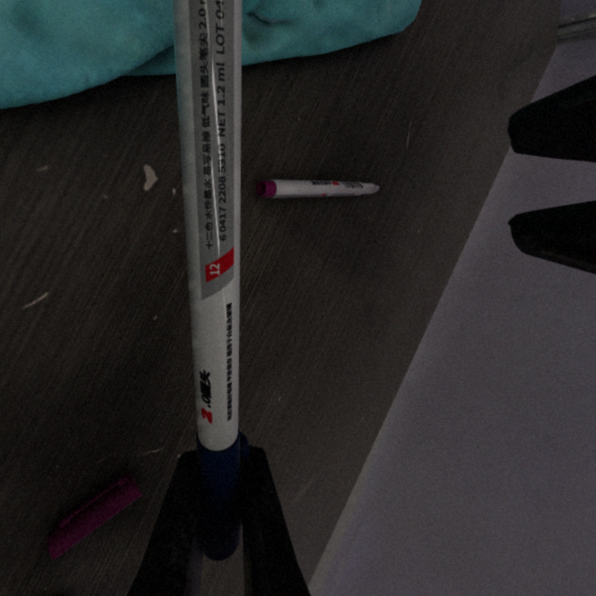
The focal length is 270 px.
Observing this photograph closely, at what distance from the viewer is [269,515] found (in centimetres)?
7.2

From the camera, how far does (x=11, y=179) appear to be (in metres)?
0.064

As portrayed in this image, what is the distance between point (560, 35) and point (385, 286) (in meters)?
0.653

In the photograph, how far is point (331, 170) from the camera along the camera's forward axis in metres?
0.189

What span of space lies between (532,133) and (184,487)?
13.4 cm

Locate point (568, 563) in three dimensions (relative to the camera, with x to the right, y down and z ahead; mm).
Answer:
(286, 284, 460)

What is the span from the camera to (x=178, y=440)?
0.175 m

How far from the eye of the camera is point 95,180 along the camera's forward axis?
0.270ft

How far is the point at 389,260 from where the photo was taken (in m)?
0.319

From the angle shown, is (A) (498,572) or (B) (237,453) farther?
(A) (498,572)

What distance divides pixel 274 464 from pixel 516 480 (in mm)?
365

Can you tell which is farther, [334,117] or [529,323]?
[529,323]

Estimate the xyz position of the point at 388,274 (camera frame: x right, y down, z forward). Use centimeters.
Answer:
(8.8, -3.6, 33.0)

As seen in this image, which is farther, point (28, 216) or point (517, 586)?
point (517, 586)

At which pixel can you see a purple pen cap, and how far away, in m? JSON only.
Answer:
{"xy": [85, 517], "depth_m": 0.133}

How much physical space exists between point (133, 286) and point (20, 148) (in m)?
0.066

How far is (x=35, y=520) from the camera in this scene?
121 millimetres

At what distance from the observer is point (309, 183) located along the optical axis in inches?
6.40

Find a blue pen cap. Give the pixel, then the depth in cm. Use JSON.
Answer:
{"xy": [223, 536], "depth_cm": 8.2}
